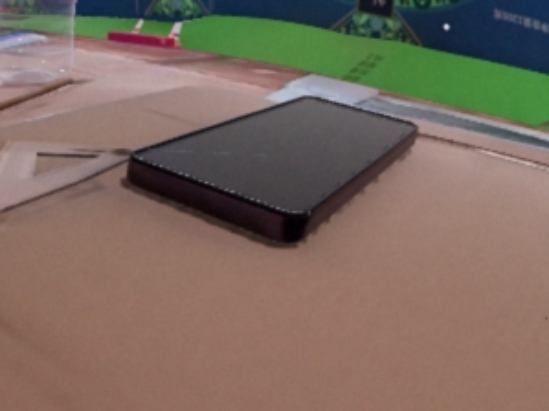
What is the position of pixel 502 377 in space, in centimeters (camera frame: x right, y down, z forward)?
(6.2, 4.6, 14.6)

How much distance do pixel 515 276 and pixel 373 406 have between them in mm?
93

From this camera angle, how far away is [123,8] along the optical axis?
61.3cm

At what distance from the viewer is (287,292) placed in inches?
6.67

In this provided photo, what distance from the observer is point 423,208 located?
24.1cm

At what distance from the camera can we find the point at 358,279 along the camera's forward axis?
18.2 cm

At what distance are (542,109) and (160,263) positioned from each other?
0.404 m

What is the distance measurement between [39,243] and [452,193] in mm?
181

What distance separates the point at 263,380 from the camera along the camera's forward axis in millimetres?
133

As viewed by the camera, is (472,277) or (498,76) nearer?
(472,277)

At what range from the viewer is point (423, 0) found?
502 mm

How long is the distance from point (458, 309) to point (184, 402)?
9.2 centimetres

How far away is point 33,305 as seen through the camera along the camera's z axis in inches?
5.54

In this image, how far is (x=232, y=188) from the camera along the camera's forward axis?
20.6 cm

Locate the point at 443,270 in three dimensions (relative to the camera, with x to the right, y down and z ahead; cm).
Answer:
(5.8, 2.2, 19.4)

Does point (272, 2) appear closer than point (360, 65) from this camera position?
No

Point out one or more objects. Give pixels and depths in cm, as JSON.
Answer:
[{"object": "black phone", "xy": [285, 162], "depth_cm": 23.8}, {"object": "triangle ruler", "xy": [6, 195], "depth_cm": 19.0}]

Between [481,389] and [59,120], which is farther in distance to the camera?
[59,120]
